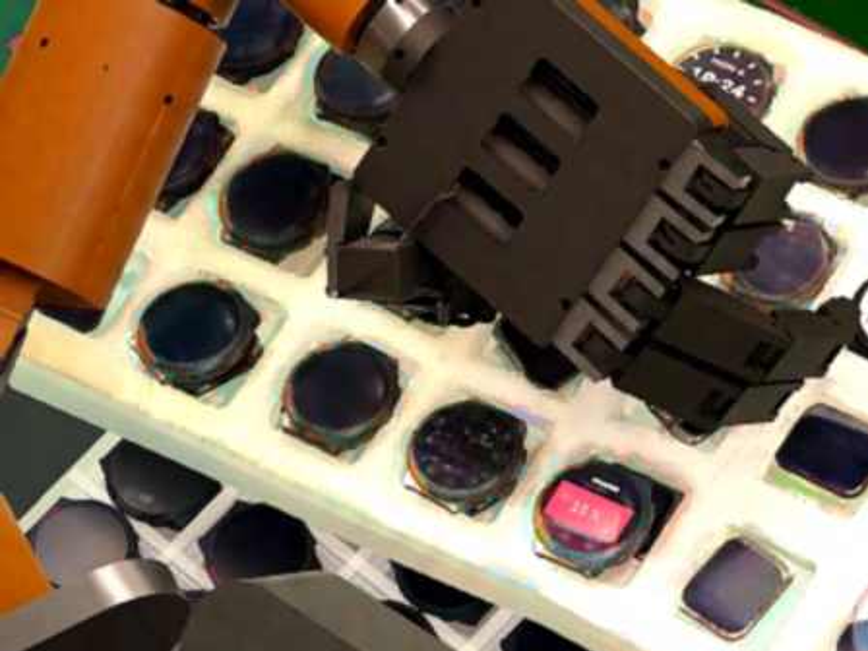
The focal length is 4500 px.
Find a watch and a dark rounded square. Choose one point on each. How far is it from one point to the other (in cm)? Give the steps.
Watch: pixel (613, 502), depth: about 204.0 cm
Dark rounded square: pixel (723, 609), depth: about 202.0 cm
Gap in the image plane: about 6.9 cm
Depth gap = 204.0 - 202.0 = 2.0 cm
Straight-line distance = sqrt(gap in the image plane^2 + depth gap^2) = sqrt(6.9^2 + 2.0^2) = 7.2 cm
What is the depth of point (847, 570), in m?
2.014
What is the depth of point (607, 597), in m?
2.026
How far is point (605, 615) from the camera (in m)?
2.022
